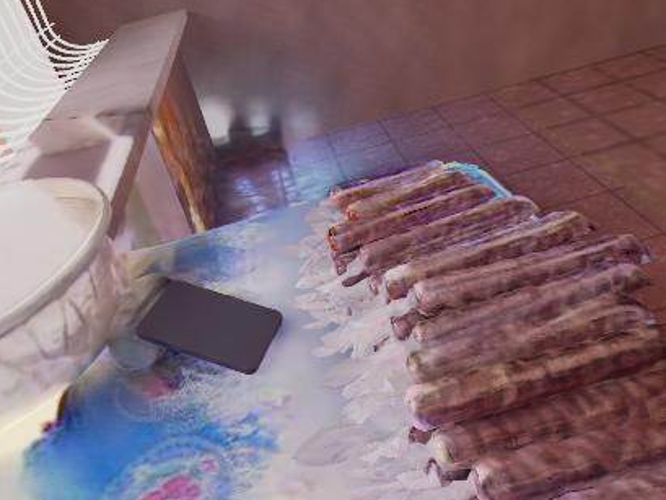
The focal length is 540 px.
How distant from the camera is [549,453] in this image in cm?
23.0

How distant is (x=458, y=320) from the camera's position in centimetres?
27.5

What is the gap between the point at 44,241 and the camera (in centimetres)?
48.4

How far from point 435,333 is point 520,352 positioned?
1.64 inches

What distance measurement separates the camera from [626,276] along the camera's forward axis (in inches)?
11.07

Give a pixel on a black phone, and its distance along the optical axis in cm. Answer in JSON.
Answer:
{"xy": [214, 320], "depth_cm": 48.3}

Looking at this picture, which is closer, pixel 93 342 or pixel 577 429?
pixel 577 429

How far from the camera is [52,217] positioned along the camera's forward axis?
52.2cm

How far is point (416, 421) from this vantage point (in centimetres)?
24.6

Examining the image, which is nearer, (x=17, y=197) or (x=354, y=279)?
(x=354, y=279)

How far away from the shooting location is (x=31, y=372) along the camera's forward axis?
447 millimetres

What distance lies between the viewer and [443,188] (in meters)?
0.434

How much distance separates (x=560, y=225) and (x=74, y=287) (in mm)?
399

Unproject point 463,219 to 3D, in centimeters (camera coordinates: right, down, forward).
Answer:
(9.0, -2.1, 37.4)

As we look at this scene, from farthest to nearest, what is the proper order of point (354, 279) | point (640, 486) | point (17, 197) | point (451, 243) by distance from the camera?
point (17, 197) → point (354, 279) → point (451, 243) → point (640, 486)

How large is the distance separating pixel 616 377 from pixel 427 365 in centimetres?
8.4

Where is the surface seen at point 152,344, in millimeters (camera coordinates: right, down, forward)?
(-162, 84, 481)

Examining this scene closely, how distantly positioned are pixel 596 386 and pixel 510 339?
42 millimetres
